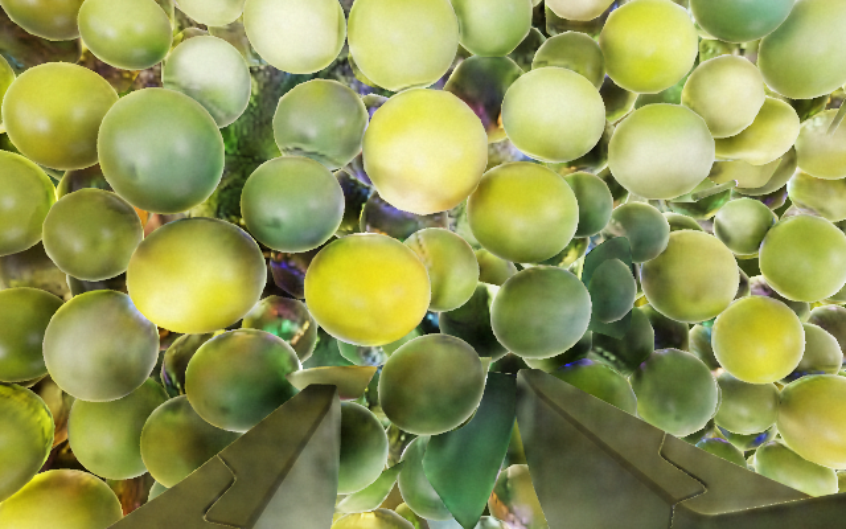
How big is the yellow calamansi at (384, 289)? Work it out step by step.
Real size: about 2.3 cm
Endpoints: (304, 289), (430, 289)
Size in the image = 430 - 304 = 126 px
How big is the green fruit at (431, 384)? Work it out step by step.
Real size: about 2.1 cm
Endpoints: (378, 384), (485, 384)
Size in the image = 485 - 378 = 107 px
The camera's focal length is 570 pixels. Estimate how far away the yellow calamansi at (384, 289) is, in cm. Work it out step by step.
Depth = focal length * real size / size in the image = 570 * 2.3 / 126 = 10.4 cm
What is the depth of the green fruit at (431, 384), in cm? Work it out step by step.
Depth = focal length * real size / size in the image = 570 * 2.1 / 107 = 11.2 cm
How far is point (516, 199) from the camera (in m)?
0.109
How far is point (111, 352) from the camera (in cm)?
10.3
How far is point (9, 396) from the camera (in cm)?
11.5
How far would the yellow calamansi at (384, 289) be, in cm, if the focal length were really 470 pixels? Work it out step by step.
Depth = focal length * real size / size in the image = 470 * 2.3 / 126 = 8.6 cm
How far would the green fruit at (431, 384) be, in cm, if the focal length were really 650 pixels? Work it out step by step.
Depth = focal length * real size / size in the image = 650 * 2.1 / 107 = 12.8 cm
